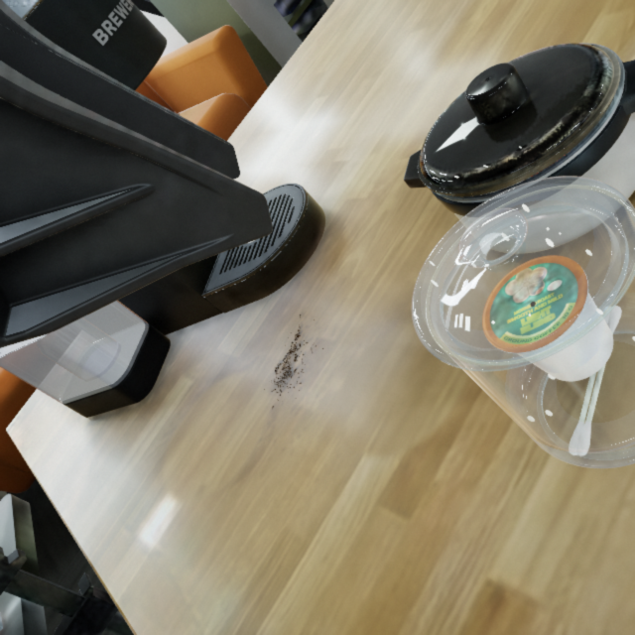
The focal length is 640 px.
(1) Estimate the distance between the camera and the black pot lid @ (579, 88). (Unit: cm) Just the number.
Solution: 33.7
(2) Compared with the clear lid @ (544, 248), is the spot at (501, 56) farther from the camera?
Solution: yep
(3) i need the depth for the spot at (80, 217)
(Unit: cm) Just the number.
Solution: 15.8
